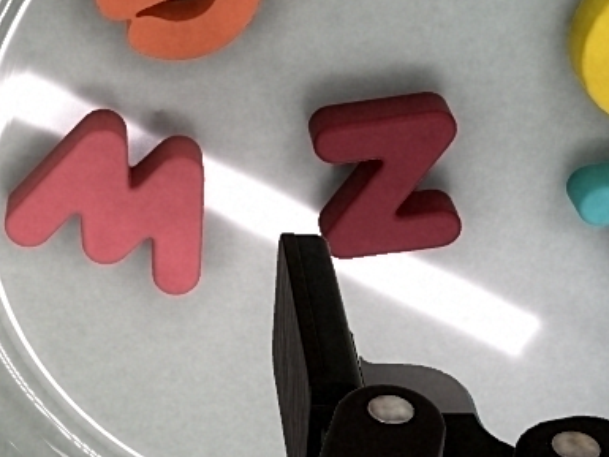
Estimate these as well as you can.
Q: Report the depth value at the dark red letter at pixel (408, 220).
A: 24.1 cm.
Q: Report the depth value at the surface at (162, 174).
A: 23.2 cm.
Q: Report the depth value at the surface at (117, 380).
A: 26.1 cm.
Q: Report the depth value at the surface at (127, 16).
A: 21.7 cm.
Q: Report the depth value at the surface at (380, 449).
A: 15.3 cm.
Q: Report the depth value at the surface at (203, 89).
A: 23.5 cm.
